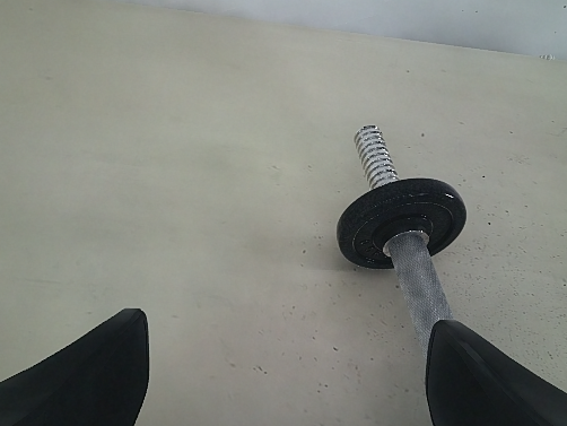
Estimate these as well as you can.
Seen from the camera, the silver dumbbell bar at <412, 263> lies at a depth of 33.1 cm.
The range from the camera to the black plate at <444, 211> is 34.6 cm.
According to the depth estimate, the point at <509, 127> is 53.6 cm from the camera.
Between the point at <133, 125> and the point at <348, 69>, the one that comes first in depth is the point at <133, 125>.
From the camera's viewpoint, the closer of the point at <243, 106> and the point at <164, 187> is the point at <164, 187>.
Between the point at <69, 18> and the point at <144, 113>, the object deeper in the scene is the point at <69, 18>.
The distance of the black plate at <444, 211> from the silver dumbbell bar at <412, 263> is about 4.6 cm.
